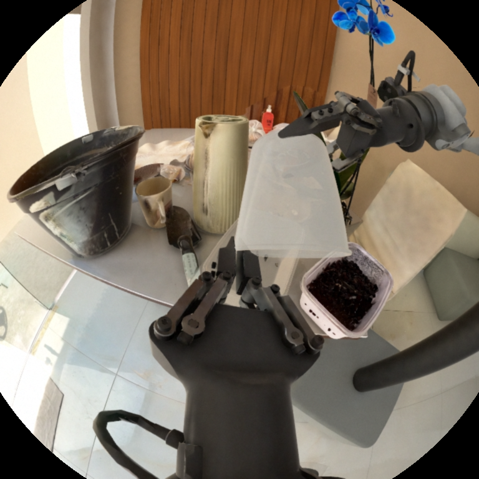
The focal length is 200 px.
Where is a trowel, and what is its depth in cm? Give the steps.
Location: (183, 226)
Edge pixels: (176, 248), (200, 237)
Span in pixels = sqrt((200 - 176)^2 + (248 - 237)^2) = 26 px
True span ≈ 5.8 cm
Depth = focal length * true span / span in pixels = 200 * 5.8 / 26 = 44.6 cm
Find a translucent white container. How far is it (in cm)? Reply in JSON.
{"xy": [278, 215], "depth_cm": 13.8}
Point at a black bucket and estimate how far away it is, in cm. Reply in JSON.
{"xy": [60, 198], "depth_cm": 22.3}
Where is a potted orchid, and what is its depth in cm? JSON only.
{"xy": [372, 96], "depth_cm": 25.6}
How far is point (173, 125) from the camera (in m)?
1.185
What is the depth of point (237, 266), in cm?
16.2
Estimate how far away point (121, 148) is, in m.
0.269
